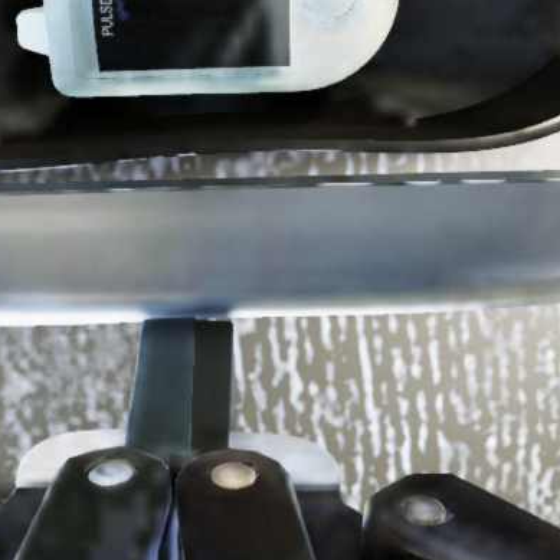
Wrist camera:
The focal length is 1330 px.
Report the depth value at point x=461, y=513.
Options: 13 centimetres | 23 centimetres | 7 centimetres
13 centimetres

Range to point x=277, y=465?
Options: 55 centimetres | 110 centimetres | 14 centimetres | 27 centimetres
14 centimetres

Is point x=314, y=5 less than 30 centimetres from the camera?
Options: Yes | No
Yes

Point x=218, y=362: more than 30 centimetres from the lens or not?
Options: No | Yes
No

Which is nearest the camera out of point x=203, y=389 and point x=488, y=16?
Options: point x=203, y=389 | point x=488, y=16
point x=203, y=389

Can you tell how far point x=134, y=537 is from the camera?
Options: 27 centimetres | 12 centimetres | 58 centimetres | 6 centimetres
12 centimetres

what's the real distance point x=218, y=362 to point x=134, y=537
Options: 4 centimetres | 7 centimetres
4 centimetres

How much is the distance from point x=488, y=16 to point x=277, y=465?
Options: 62 centimetres | 14 centimetres | 23 centimetres | 37 centimetres
14 centimetres

